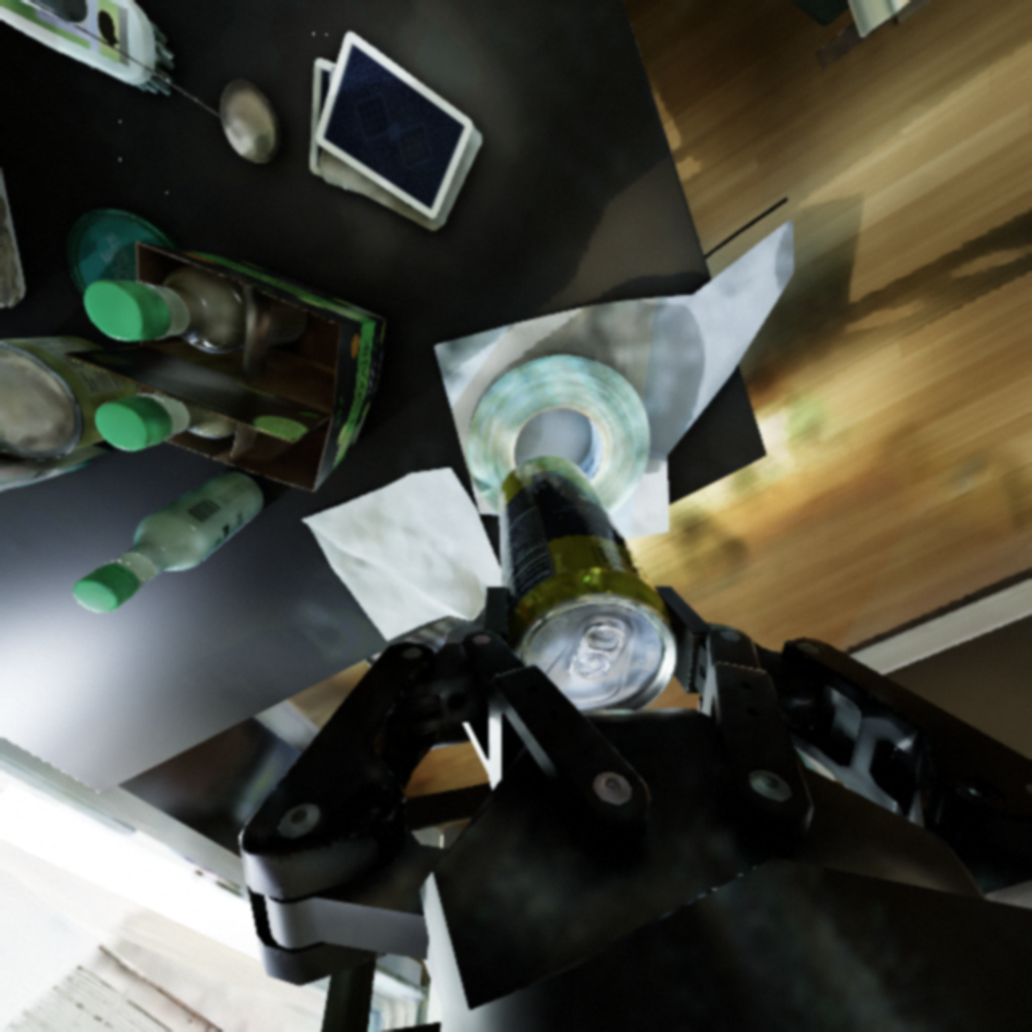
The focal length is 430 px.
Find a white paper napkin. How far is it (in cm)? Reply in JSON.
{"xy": [423, 520], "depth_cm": 42.7}
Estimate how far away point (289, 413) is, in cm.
24.7
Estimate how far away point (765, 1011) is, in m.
0.030
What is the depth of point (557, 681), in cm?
14.3
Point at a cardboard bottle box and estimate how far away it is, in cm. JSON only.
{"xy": [315, 379], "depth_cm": 32.0}
